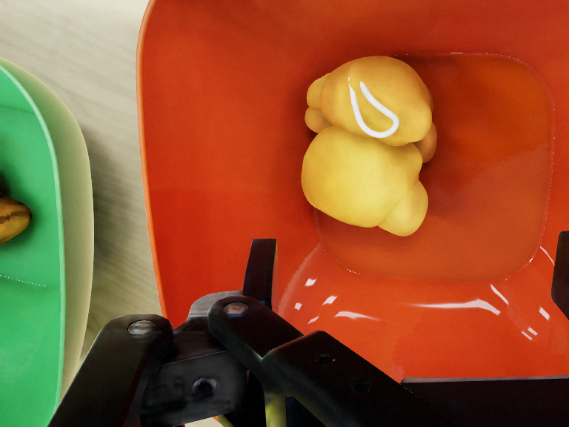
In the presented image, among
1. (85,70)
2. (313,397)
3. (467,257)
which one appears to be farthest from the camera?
(85,70)

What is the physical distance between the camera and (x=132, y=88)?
29.4 cm

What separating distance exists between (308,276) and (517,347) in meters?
0.10

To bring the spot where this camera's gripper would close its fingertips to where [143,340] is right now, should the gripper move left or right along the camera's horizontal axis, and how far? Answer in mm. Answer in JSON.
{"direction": "left", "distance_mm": 64}

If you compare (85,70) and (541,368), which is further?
(85,70)

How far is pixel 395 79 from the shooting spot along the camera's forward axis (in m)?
0.22

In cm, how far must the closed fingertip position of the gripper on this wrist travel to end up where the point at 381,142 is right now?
6.8

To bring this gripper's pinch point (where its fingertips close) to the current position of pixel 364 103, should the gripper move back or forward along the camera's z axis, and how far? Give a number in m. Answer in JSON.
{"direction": "forward", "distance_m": 0.045}

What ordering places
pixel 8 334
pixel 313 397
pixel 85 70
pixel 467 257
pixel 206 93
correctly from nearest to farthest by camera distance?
pixel 313 397 → pixel 206 93 → pixel 467 257 → pixel 85 70 → pixel 8 334

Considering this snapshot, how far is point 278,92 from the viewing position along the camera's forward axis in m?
0.25

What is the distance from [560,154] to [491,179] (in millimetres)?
29

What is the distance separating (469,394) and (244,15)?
0.564ft

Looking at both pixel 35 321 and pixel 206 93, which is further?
pixel 35 321

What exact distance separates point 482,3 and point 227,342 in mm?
170

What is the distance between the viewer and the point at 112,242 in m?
0.33

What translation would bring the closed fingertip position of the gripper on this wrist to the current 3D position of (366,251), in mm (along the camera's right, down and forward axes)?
(3, 7, 109)

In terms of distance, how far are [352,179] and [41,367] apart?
0.21 meters

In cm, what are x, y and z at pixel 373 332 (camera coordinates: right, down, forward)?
(4.2, 5.6, 26.9)

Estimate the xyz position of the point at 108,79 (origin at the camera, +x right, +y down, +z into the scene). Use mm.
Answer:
(-91, -69, 297)

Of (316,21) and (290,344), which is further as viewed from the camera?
(316,21)

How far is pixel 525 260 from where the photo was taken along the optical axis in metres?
0.26

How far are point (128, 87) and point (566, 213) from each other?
0.708ft

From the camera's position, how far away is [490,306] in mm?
263

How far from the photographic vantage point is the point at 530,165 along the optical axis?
0.25 meters

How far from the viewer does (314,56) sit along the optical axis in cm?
25.0

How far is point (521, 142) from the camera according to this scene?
246mm

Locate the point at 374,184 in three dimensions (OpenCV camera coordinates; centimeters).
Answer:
(3.5, -1.1, 22.4)
